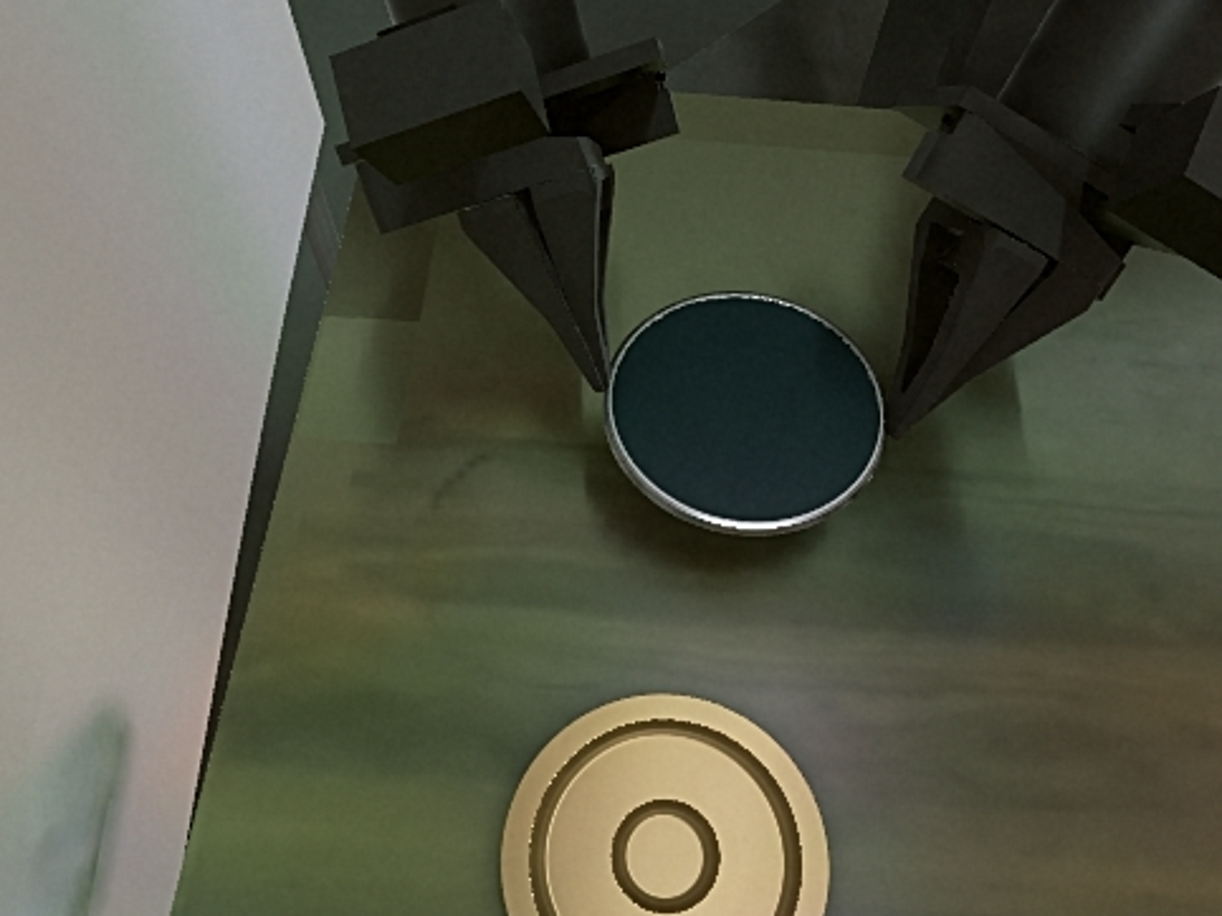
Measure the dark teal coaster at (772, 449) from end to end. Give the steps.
Physical span ≈ 10.4 cm
Endpoints: (602, 413), (882, 413)
Span in pixels = 882 - 602 = 280 px
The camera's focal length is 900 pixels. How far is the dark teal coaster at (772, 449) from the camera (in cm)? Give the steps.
Distance = focal length × physical span / span in pixels = 900 × 10.4 / 280 = 33.4 cm
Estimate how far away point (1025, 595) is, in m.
0.362
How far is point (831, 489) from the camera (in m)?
0.321
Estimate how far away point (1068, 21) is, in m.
0.268
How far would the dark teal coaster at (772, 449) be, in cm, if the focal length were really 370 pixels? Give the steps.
Distance = focal length × physical span / span in pixels = 370 × 10.4 / 280 = 13.7 cm
